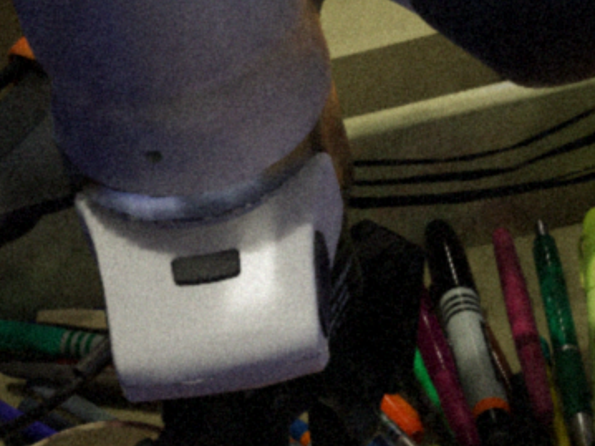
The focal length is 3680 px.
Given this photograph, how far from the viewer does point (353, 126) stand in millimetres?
1455

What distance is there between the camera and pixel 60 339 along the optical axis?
1504mm

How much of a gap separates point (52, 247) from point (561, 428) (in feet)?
0.803

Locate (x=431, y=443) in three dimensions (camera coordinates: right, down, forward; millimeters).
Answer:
(51, 84, 1408)

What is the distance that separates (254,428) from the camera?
122.5cm

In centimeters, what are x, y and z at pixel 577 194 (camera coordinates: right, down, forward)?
(11.2, -1.1, 146.4)

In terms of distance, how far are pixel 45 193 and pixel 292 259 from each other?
0.110 m

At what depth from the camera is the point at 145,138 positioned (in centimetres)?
109.4

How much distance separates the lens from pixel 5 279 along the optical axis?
151.5 centimetres

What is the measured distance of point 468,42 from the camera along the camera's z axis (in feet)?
3.505

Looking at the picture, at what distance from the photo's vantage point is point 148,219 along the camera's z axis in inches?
43.92

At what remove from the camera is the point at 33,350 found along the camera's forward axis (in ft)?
4.957

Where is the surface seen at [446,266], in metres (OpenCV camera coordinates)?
(0.059, 0.017, 1.442)

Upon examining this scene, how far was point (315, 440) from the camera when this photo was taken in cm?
129.2
